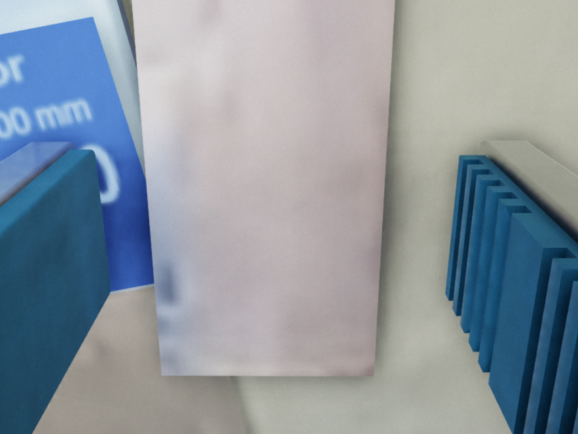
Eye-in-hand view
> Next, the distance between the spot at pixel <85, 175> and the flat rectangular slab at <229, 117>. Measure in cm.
About 2.0 cm
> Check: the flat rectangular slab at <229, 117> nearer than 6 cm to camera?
No
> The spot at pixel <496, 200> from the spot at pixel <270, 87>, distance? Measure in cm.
About 3.1 cm
